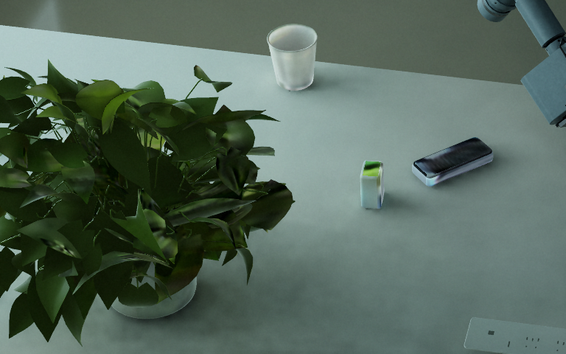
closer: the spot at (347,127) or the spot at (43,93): the spot at (43,93)
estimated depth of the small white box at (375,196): 2.90 m
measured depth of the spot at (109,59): 3.28 m
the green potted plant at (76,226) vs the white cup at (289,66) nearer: the green potted plant
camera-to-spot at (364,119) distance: 3.10 m
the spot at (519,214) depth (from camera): 2.89 m
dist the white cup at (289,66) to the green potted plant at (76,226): 0.71 m
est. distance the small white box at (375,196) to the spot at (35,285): 0.56 m
